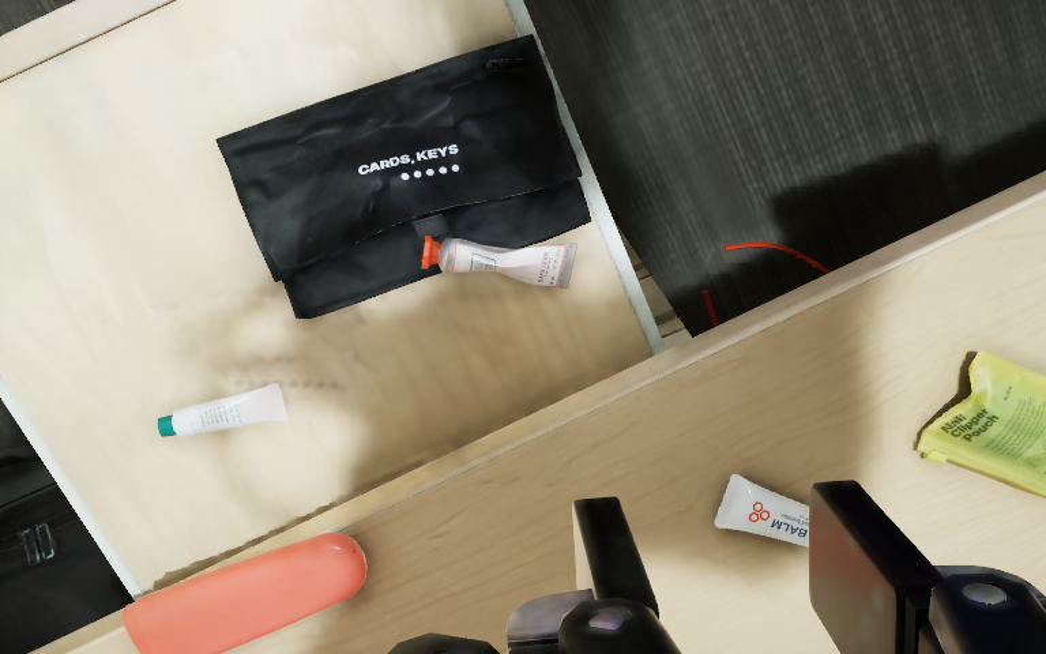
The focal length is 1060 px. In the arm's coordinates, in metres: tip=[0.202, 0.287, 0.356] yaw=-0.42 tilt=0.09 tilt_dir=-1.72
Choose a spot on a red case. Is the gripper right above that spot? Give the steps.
Red case: at (285, 598)
Going straight down, the gripper lands at: (528, 158)
Offset right in the image ≈ -0.139 m
Offset up in the image ≈ -0.201 m
Image right, in the arm's axes = (cos(yaw), sin(yaw)) = (cos(-0.42), sin(-0.42)) = (0.913, -0.408)
Image up, in the arm's axes = (-sin(yaw), cos(yaw)) = (0.408, 0.913)
Move = offset right * image right + offset up * image up = -0.139 * (0.913, -0.408) + (-0.201) * (0.408, 0.913) = (-0.209, -0.127) m
Goal = tip + move = (0.202, 0.287) + (-0.209, -0.127) = (-0.007, 0.160) m
Distance to move = sqrt((-0.209)^2 + (-0.127)^2) = 0.245 m
Lined up (within 0.02 m)? 0.245 >= 0.02, so no
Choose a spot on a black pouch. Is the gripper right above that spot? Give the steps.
Black pouch: at (474, 154)
Going straight down, the gripper lands at: (528, 158)
Offset right in the image ≈ -0.027 m
Offset up in the image ≈ 0.004 m
Image right, in the arm's axes = (cos(yaw), sin(yaw)) = (cos(-0.42), sin(-0.42)) = (0.913, -0.408)
Image up, in the arm's axes = (-sin(yaw), cos(yaw)) = (0.408, 0.913)
Move = offset right * image right + offset up * image up = -0.027 * (0.913, -0.408) + 0.004 * (0.408, 0.913) = (-0.023, 0.015) m
Goal = tip + move = (0.202, 0.287) + (-0.023, 0.015) = (0.179, 0.302) m
Distance to move = sqrt((-0.023)^2 + 0.015^2) = 0.027 m
Lined up (within 0.02 m)? 0.027 >= 0.02, so no
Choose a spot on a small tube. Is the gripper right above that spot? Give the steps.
Small tube: at (745, 507)
Going straight down, the gripper lands at: (528, 158)
Offset right in the image ≈ 0.097 m
Offset up in the image ≈ -0.175 m
Image right, in the arm's axes = (cos(yaw), sin(yaw)) = (cos(-0.42), sin(-0.42)) = (0.913, -0.408)
Image up, in the arm's axes = (-sin(yaw), cos(yaw)) = (0.408, 0.913)
Move = offset right * image right + offset up * image up = 0.097 * (0.913, -0.408) + (-0.175) * (0.408, 0.913) = (0.017, -0.199) m
Goal = tip + move = (0.202, 0.287) + (0.017, -0.199) = (0.219, 0.088) m
Distance to move = sqrt(0.017^2 + (-0.199)^2) = 0.200 m
Lined up (within 0.02 m)? 0.200 >= 0.02, so no
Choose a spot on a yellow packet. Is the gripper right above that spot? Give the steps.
Yellow packet: at (1016, 410)
Going straight down, the gripper lands at: (528, 158)
Offset right in the image ≈ 0.229 m
Offset up in the image ≈ -0.128 m
Image right, in the arm's axes = (cos(yaw), sin(yaw)) = (cos(-0.42), sin(-0.42)) = (0.913, -0.408)
Image up, in the arm's axes = (-sin(yaw), cos(yaw)) = (0.408, 0.913)
Move = offset right * image right + offset up * image up = 0.229 * (0.913, -0.408) + (-0.128) * (0.408, 0.913) = (0.157, -0.210) m
Goal = tip + move = (0.202, 0.287) + (0.157, -0.210) = (0.359, 0.077) m
Distance to move = sqrt(0.157^2 + (-0.210)^2) = 0.262 m
Lined up (within 0.02 m)? 0.262 >= 0.02, so no
